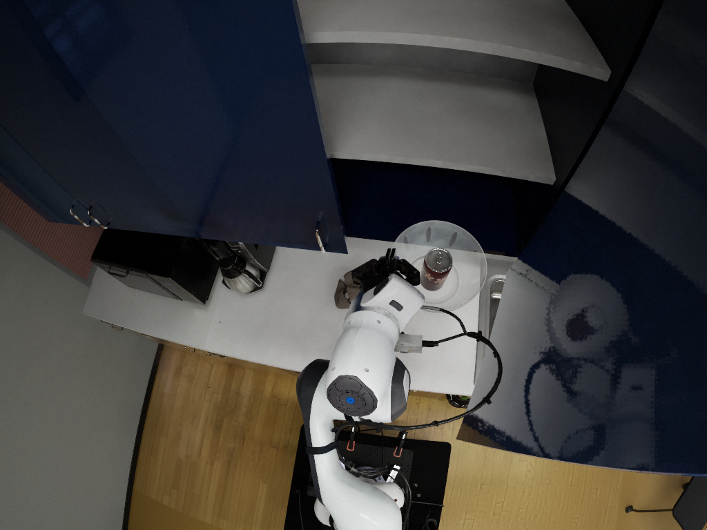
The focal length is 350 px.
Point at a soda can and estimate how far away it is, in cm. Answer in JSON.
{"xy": [438, 257], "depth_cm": 67.3}
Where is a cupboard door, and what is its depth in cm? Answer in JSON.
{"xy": [63, 121], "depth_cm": 53.3}
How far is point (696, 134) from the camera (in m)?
0.165
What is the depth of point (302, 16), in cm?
43.1
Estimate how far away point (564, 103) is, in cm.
51.6
